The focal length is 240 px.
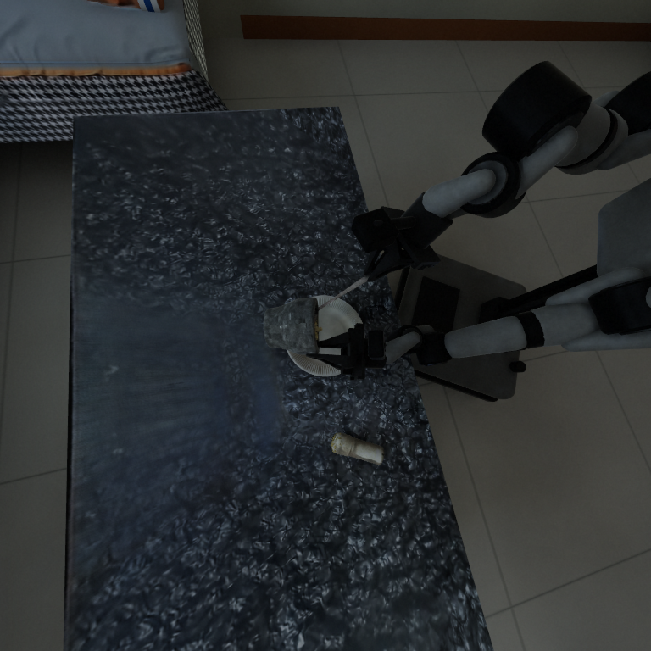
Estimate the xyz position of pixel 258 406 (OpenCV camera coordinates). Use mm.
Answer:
(-139, 169, 504)

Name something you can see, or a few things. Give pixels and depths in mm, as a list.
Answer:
- beige stone pestle [375, 454]: 473 mm
- dark grey stone mortar [284, 328]: 417 mm

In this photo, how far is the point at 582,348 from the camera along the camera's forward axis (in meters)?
0.381

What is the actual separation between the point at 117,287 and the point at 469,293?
1073 millimetres

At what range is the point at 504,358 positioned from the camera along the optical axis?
0.869 meters

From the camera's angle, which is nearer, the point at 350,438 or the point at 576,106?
the point at 576,106

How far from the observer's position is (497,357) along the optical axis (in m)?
0.867

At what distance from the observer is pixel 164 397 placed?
0.488 meters

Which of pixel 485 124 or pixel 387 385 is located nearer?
pixel 485 124

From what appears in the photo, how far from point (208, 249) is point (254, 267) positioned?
0.117m

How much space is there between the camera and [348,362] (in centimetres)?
42.1

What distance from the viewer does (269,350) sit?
20.98 inches

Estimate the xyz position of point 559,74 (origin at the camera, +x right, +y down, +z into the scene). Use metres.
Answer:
(0.201, -0.216, 0.208)

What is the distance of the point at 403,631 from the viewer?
44.0cm

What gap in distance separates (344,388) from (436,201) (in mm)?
387

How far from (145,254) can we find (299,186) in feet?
1.347

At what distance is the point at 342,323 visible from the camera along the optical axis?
0.564 meters

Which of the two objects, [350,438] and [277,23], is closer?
[350,438]
